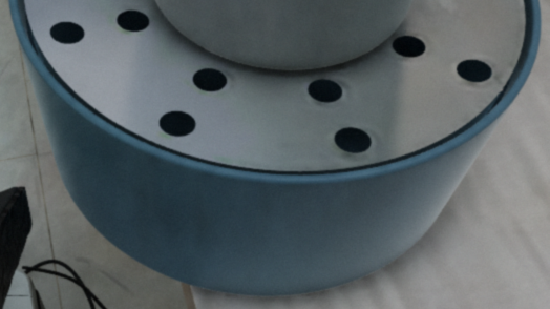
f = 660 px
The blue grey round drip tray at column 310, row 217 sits 7 mm from the gripper's fingertips.
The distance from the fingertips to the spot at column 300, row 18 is 39 mm.
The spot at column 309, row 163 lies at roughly 121 mm from the camera.
